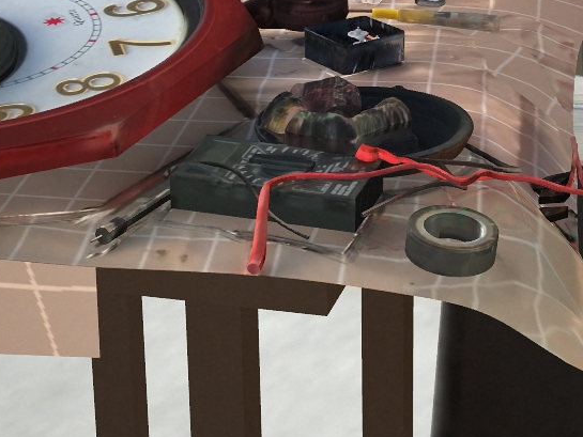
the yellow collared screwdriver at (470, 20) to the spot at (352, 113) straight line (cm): 29
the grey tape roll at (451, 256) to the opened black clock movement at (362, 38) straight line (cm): 39
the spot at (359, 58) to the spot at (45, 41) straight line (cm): 24
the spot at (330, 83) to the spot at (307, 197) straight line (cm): 19
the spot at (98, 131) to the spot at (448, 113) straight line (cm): 26
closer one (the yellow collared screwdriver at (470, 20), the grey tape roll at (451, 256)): grey tape roll
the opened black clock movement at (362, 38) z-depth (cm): 172
